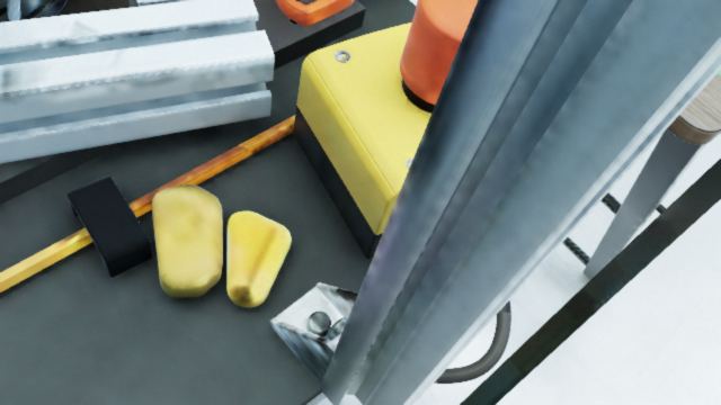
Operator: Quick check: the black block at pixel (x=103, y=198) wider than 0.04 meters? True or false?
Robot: False
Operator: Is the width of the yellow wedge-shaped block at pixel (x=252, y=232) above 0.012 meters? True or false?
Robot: True
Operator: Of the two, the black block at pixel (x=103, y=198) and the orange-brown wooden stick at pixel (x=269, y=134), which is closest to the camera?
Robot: black block
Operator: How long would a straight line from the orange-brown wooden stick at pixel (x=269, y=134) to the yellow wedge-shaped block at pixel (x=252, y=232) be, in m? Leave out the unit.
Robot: 0.054
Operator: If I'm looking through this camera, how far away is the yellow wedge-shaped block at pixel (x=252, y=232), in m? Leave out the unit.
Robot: 0.280
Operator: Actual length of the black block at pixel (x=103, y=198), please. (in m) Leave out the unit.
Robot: 0.037
